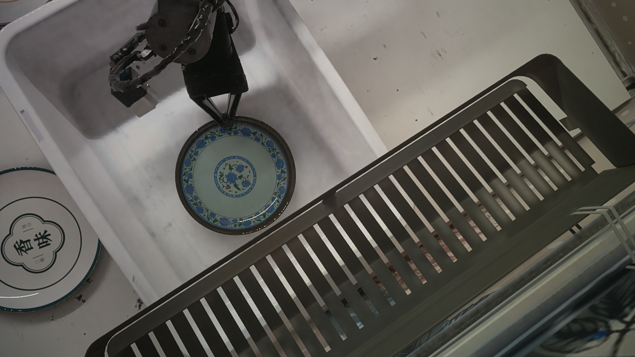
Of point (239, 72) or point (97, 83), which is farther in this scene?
point (97, 83)

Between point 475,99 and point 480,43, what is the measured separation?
0.433 m

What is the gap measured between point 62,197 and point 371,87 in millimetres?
441

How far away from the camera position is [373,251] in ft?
1.362

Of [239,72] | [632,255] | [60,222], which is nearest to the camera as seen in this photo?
[632,255]

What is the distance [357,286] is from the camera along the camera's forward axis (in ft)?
2.525

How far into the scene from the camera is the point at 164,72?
29.06 inches

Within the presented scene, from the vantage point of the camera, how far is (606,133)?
1.345 feet

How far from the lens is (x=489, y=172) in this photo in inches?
17.13

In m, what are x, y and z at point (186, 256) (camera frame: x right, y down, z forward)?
(-0.172, 0.102, 0.720)

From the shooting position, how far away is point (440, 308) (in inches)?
14.36

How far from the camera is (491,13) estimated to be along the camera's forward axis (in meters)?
0.827

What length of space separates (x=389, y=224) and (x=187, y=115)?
40.8cm

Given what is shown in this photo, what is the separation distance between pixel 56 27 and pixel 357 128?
1.167ft

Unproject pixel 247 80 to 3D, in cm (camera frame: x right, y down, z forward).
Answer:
(-9.6, -13.5, 75.4)

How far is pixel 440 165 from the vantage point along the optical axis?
1.437ft

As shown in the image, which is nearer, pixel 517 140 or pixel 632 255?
pixel 632 255
